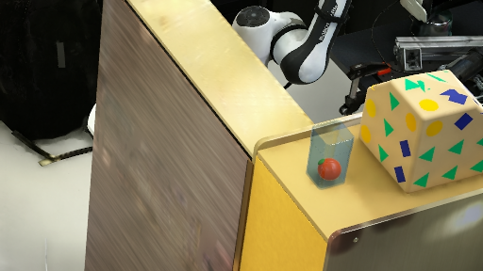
estimated width of the translucent container @ (330, 141): 7 cm
Euclidean the large patterned cube @ (420, 149)–the translucent container @ (330, 141): 17 cm
the translucent container @ (330, 141) max extent: 13 cm
